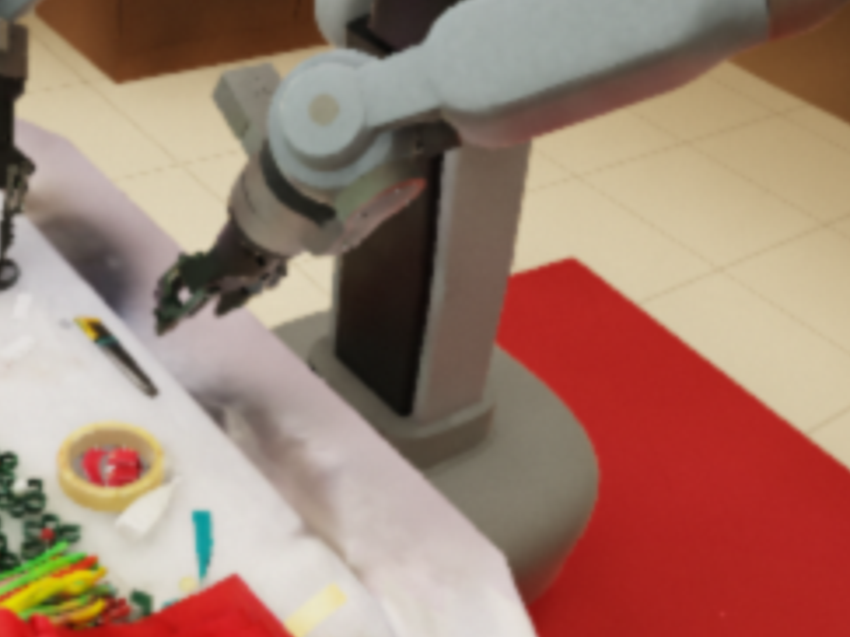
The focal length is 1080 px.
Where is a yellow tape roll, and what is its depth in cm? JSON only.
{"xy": [145, 439], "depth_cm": 96.3}
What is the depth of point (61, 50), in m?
2.885
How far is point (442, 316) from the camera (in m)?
1.293
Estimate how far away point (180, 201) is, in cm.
240.9
